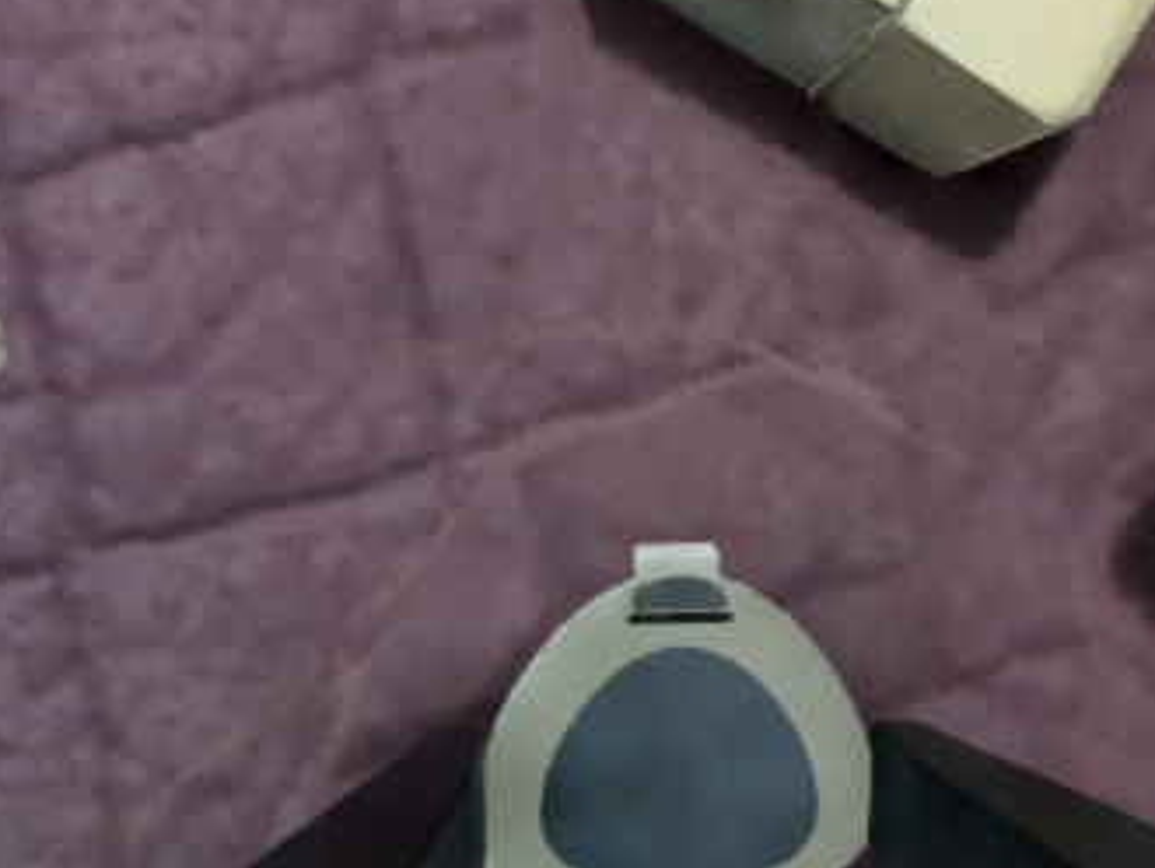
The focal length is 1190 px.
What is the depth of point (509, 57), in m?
0.16
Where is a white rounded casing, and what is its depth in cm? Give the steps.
Location: (747, 775)
Opposite edges: (493, 730), (860, 723)
Apparent span = sqrt((860 - 493)^2 + (730 - 723)^2) = 367 px
True span ≈ 3.3 cm
Depth = focal length * true span / apparent span = 1190 * 3.3 / 367 = 10.7 cm
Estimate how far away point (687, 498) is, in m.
0.17
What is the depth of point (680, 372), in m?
0.17
